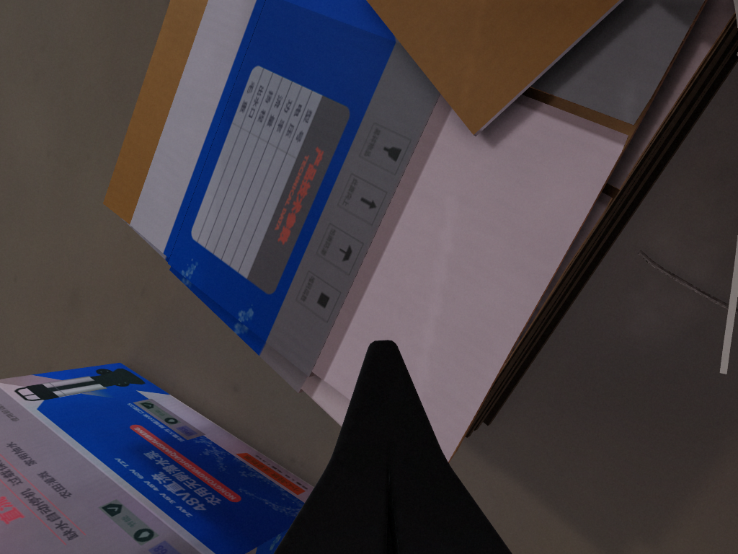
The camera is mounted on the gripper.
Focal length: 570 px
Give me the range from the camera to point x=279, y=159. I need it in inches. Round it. roughly 17in
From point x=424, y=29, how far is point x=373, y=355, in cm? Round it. roughly 30cm
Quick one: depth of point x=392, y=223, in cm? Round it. roughly 37cm
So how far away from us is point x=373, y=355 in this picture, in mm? roughly 100mm
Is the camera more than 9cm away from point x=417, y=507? no
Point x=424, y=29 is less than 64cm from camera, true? yes
